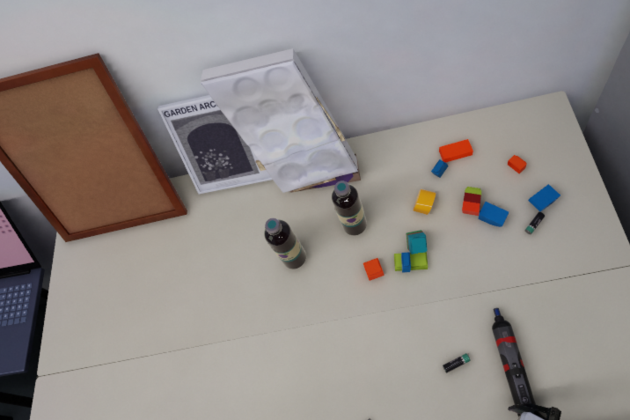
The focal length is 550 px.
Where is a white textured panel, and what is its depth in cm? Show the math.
Pixel: (281, 96)
Opposite edges: (248, 145), (323, 100)
Span in pixels = √((323 - 248)² + (145 - 100)²) = 87 px
Actual span ≈ 17.3 cm
Depth = focal length · actual span / span in pixels = 550 · 17.3 / 87 = 109.4 cm
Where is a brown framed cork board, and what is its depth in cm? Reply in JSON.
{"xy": [111, 170], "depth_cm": 114.8}
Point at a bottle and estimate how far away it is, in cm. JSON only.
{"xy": [352, 210], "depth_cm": 103.2}
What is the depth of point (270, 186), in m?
1.236
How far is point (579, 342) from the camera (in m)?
0.951
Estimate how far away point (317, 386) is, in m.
1.000
